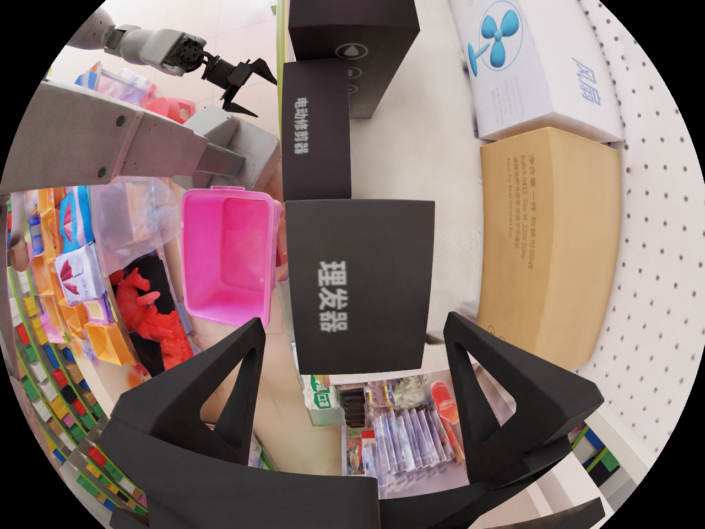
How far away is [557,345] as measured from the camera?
0.613 feet

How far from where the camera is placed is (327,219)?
9.6 centimetres

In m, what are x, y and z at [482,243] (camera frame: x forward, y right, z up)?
(0.284, 0.163, 0.026)

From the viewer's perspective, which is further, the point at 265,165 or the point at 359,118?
the point at 265,165

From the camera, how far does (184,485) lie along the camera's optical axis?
2.8cm

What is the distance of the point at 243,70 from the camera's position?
1.070ft

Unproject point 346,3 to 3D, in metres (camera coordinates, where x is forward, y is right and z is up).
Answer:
(0.075, -0.003, 0.130)

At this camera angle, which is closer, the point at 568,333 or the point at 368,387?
the point at 568,333

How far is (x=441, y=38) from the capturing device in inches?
8.31

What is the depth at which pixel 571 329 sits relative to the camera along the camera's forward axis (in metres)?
0.18

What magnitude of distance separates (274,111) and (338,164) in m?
1.63

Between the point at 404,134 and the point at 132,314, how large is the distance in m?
1.97

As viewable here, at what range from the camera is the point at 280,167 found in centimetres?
145.9

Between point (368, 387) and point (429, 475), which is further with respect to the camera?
point (368, 387)

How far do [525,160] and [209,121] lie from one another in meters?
1.37

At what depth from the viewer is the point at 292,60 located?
21.3 cm

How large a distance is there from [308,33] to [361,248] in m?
0.11
